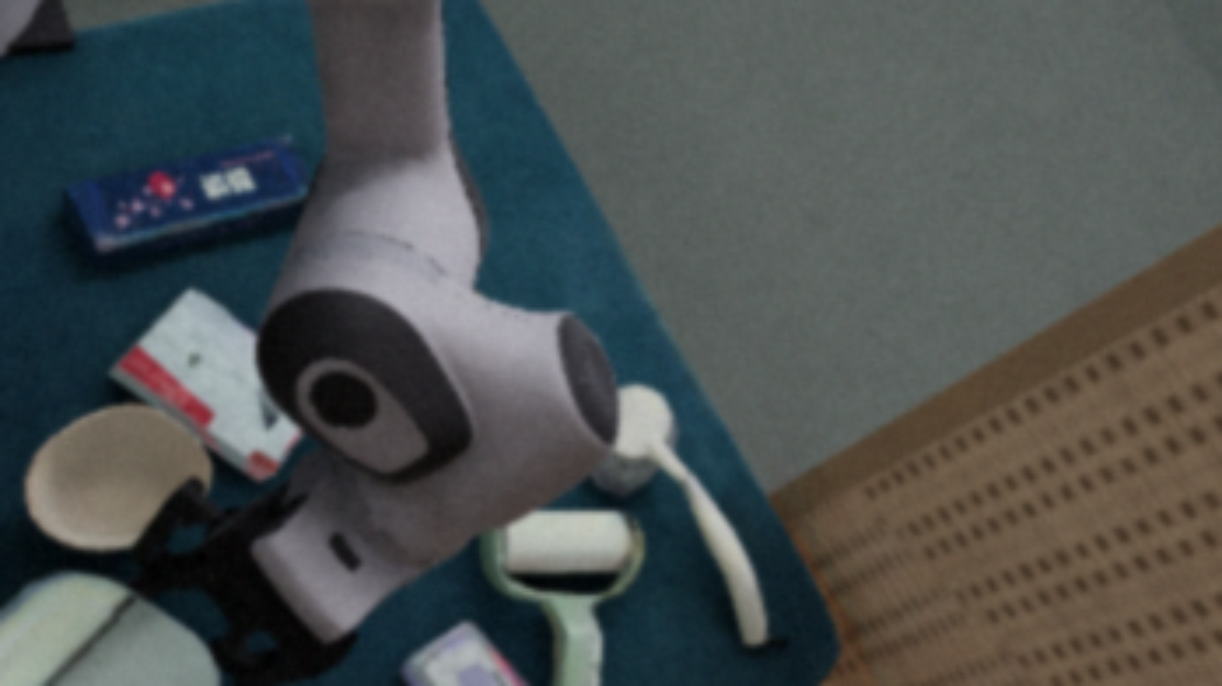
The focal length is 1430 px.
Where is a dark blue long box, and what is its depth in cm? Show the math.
Position in the image: (204, 180)
Edges: (74, 228), (307, 170)
Size in the image = √((307 - 74)² + (228 - 170)²) = 240 px
True size ≈ 17.6 cm
Depth = focal length × true size / size in the image = 1430 × 17.6 / 240 = 104.9 cm
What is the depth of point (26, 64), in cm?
104.6
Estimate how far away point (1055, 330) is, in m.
0.90
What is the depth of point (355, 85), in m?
0.69
